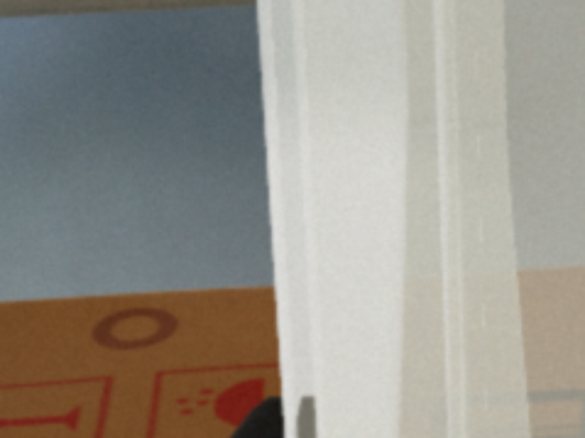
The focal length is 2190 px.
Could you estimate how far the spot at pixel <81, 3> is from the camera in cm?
Approximately 84.4 centimetres.
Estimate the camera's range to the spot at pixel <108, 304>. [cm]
Approximately 41.2 centimetres.
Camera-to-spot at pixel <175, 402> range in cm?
Approximately 37.4 centimetres.
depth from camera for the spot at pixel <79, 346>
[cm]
Approximately 39.7 centimetres.
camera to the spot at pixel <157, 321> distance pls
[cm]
Approximately 40.4 centimetres.
